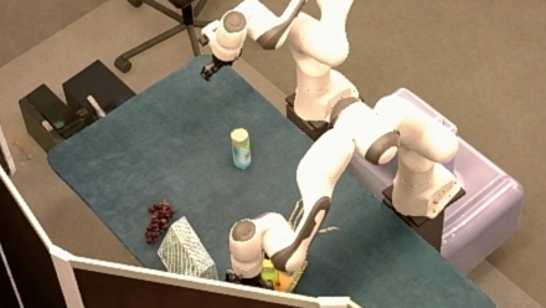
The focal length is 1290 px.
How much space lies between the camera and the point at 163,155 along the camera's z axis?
4.247 m

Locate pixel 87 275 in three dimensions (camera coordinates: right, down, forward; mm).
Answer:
(-403, 263, 2825)

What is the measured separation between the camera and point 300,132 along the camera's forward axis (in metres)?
4.283

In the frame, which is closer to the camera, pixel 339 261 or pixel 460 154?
pixel 339 261

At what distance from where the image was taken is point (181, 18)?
5.506 m

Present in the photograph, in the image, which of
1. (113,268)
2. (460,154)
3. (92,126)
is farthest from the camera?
(460,154)

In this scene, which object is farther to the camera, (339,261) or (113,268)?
(339,261)

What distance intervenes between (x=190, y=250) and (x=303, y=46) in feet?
2.390

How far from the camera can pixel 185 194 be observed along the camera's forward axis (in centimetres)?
414.7

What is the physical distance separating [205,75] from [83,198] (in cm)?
58.0

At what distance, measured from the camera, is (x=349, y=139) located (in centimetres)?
349.0

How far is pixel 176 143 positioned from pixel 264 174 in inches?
12.71

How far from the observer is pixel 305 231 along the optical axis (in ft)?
11.597

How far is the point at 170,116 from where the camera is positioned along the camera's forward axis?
14.272 ft

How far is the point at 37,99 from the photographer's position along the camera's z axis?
16.890ft

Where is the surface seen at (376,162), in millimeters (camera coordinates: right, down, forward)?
(280, 22, 3500)

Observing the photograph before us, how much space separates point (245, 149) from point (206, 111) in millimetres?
299
